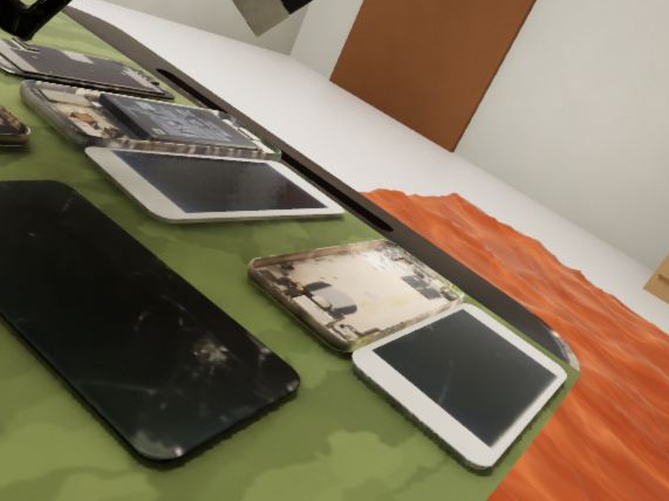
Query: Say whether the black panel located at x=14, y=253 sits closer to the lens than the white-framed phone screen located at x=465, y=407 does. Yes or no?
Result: yes
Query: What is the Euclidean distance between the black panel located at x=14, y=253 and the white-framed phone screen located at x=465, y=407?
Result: about 7.2 inches
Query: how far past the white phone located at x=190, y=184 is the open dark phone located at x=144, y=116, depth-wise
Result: about 1.9 inches
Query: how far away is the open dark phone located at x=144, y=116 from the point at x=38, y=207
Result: about 6.0 inches
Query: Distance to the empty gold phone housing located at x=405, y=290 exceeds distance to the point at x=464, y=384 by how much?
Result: about 2.8 inches
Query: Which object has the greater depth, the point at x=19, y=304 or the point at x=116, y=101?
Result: the point at x=116, y=101
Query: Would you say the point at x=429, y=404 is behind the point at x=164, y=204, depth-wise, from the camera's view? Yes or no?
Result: no
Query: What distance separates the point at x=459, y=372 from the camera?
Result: about 10.6 inches
